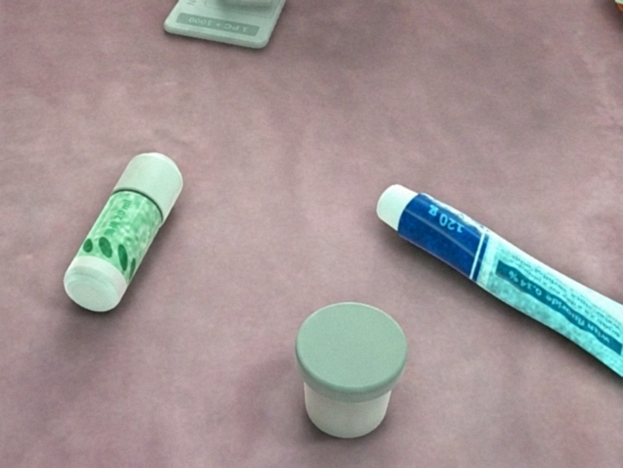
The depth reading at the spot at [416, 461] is 61 centimetres.
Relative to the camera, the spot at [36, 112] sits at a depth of 79 centimetres.
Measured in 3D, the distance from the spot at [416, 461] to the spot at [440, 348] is 8 centimetres.
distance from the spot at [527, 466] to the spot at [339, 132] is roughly 27 centimetres
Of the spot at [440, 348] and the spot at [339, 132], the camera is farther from the spot at [339, 132].
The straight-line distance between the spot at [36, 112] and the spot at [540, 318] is 36 centimetres.
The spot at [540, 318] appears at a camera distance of 67 centimetres.
